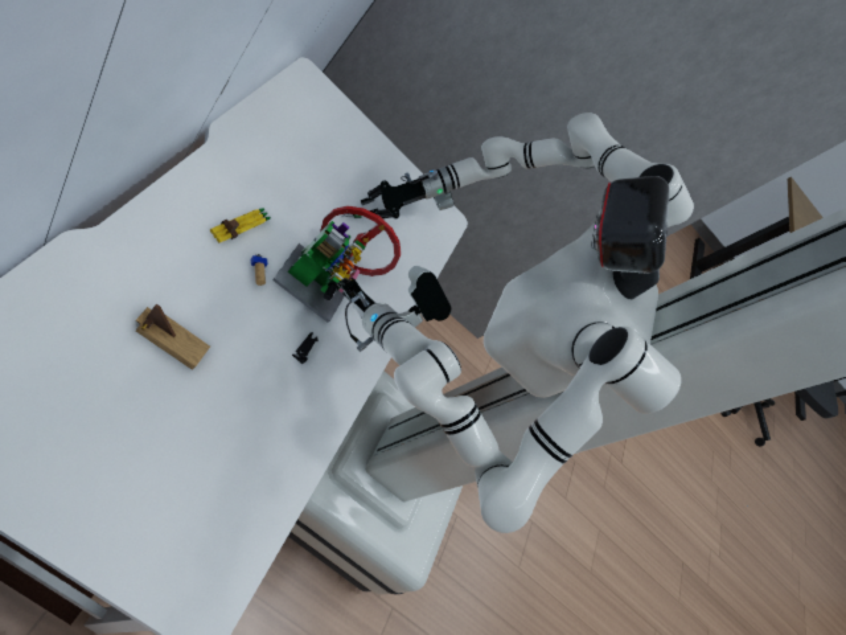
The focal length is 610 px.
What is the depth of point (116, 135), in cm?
89.7
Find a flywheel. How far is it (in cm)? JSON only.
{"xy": [381, 222], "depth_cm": 120.8}
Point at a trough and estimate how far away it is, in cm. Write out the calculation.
Position in the image: (169, 330)
Edges: (141, 313), (200, 360)
Apparent size = √((200 − 141)² + (360 − 313)²) = 75 px
True size ≈ 12.3 cm
Distance from the camera = focal length × true size / apparent size = 610 × 12.3 / 75 = 100.0 cm
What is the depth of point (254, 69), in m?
1.247
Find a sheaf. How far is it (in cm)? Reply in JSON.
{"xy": [220, 233], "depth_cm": 117.8}
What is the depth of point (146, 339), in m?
1.025
